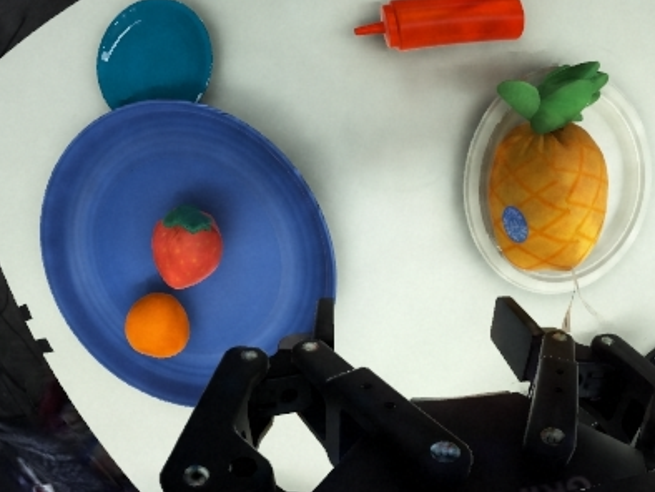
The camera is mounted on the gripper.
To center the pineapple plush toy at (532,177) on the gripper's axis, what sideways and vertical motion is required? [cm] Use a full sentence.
To line the gripper up with the pineapple plush toy at (532,177) in its own frame, it should move 7.9 centimetres to the right and 5.6 centimetres up.
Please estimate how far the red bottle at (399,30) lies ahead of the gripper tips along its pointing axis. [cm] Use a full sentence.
The approach depth from the fingertips to the red bottle at (399,30) is about 8.3 centimetres.
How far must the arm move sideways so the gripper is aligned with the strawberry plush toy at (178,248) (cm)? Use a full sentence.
The side-to-side move that centers the gripper on the strawberry plush toy at (178,248) is 13.5 centimetres to the left.
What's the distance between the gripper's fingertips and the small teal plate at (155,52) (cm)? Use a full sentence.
The Euclidean distance from the gripper fingertips to the small teal plate at (155,52) is 24.6 centimetres.
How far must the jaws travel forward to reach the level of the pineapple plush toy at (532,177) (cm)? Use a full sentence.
The gripper's remaining advance to be level with the pineapple plush toy at (532,177) is 5.0 centimetres.
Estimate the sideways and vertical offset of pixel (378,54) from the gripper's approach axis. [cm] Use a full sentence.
Aligning the claw with pixel (378,54) in the gripper's frame takes 0.6 centimetres to the left and 13.3 centimetres up.
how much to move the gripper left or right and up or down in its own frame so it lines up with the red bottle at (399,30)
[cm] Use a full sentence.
The sideways and vertical offset from the gripper's axis to the red bottle at (399,30) is 0.4 centimetres to the right and 14.1 centimetres up.
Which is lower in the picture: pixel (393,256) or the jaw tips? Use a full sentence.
In the picture, the jaw tips appear lower than pixel (393,256).
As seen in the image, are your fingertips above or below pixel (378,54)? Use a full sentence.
The fingertips appear below pixel (378,54) in the image.
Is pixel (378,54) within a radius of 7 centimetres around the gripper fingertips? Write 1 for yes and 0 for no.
0
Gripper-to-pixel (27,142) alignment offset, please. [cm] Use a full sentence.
Getting the TCP in line with pixel (27,142) takes 31.9 centimetres to the left and 9.0 centimetres up.
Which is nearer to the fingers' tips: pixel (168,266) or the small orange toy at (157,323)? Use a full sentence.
Between pixel (168,266) and the small orange toy at (157,323), the end effector is closest to pixel (168,266).
